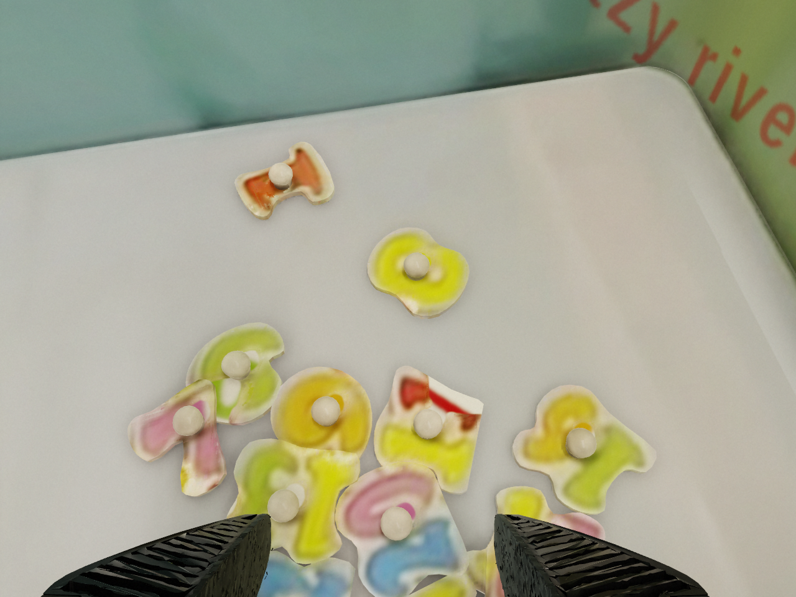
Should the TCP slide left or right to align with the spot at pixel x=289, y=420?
Left

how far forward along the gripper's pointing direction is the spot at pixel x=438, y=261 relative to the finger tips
0.138 m

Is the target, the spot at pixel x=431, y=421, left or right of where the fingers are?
Right

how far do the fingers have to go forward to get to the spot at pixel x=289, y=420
0.096 m

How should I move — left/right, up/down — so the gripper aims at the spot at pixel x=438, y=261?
Right 0.023 m and up 0.059 m

